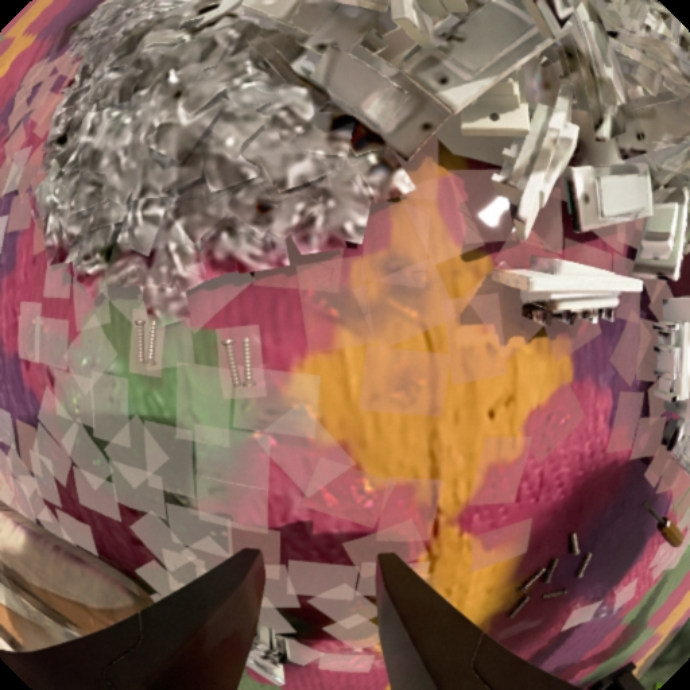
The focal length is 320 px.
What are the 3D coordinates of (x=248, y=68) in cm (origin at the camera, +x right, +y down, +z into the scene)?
(-3.0, -8.7, 7.1)

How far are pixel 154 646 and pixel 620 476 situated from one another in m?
0.181

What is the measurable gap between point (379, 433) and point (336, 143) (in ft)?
0.306

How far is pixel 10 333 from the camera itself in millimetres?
101

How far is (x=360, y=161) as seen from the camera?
90 millimetres

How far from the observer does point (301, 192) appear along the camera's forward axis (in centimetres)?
9.6

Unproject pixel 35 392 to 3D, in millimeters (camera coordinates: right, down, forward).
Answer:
(-149, 23, 102)

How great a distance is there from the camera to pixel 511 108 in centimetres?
7.5

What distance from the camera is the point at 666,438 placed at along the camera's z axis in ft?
0.332

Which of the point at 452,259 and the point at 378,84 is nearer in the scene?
the point at 378,84

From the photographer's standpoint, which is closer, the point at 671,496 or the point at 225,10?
the point at 225,10

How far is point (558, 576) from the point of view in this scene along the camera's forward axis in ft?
0.356

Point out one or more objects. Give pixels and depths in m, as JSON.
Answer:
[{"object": "clear screw packet", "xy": [237, 382], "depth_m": 0.097}, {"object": "white plastic fitting", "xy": [553, 286], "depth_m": 0.078}]

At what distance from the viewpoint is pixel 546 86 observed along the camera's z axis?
7.6 centimetres

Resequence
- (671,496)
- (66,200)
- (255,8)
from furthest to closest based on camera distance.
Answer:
(671,496) > (66,200) > (255,8)

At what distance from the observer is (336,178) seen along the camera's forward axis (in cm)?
9.0

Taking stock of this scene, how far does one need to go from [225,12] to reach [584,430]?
0.686 feet

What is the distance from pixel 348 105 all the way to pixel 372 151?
1.7 cm
